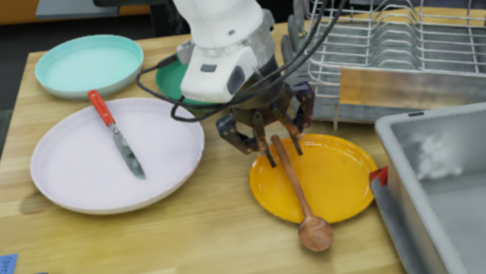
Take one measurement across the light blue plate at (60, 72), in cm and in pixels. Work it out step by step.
Actual size ≈ 18.3 cm
Edge pixels: (35, 76), (142, 58)
Apparent size = sqrt((142 - 35)^2 + (76 - 58)^2) = 109 px
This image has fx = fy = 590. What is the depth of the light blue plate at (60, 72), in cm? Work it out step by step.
Depth = focal length * actual size / apparent size = 590 * 18.3 / 109 = 99.1 cm
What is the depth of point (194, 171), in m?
0.841
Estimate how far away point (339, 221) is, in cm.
74.4
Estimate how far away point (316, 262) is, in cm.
71.0
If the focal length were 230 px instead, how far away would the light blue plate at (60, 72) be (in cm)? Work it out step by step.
Depth = focal length * actual size / apparent size = 230 * 18.3 / 109 = 38.6 cm
